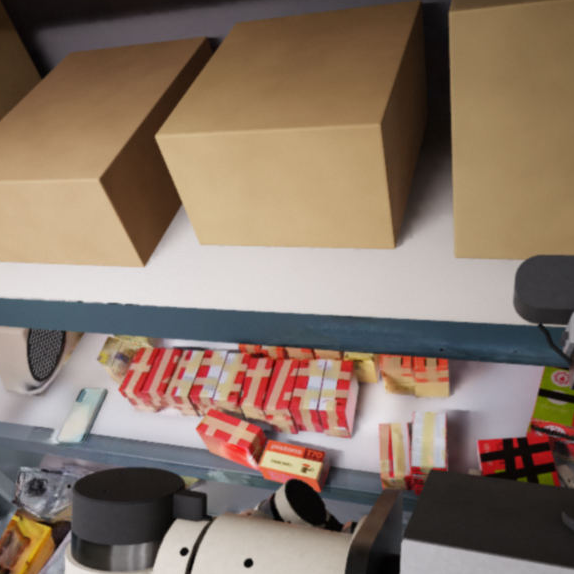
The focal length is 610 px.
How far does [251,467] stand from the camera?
4.011ft

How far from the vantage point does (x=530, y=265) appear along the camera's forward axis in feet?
1.537

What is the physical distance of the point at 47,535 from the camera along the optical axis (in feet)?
5.590

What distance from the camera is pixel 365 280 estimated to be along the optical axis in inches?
33.08

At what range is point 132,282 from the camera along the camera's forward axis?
94.9 centimetres

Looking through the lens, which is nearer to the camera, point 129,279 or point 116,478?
point 116,478

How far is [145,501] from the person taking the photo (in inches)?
21.11

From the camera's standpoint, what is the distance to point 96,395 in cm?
144.9

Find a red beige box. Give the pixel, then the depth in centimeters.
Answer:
(260,371), 128.1 centimeters

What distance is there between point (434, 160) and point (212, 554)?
724 mm

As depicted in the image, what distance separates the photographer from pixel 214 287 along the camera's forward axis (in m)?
0.898

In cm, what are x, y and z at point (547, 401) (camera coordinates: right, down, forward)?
(45.8, 20.4, 107.1)

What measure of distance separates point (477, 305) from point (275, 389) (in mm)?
577

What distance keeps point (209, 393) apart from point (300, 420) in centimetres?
20.2

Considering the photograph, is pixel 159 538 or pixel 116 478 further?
pixel 116 478

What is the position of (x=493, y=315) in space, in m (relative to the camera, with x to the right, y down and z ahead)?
(0.252, 0.037, 0.749)

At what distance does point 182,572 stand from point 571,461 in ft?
2.772

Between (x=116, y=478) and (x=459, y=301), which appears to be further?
(x=459, y=301)
